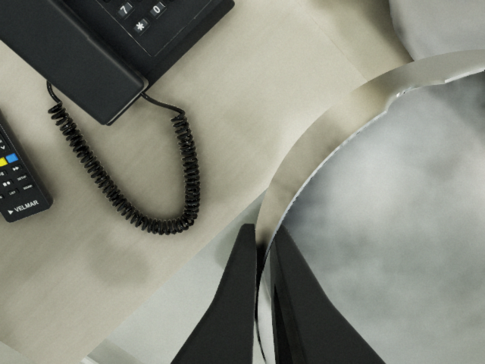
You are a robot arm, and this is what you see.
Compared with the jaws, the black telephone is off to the left.
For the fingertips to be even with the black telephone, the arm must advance 18.7 cm.
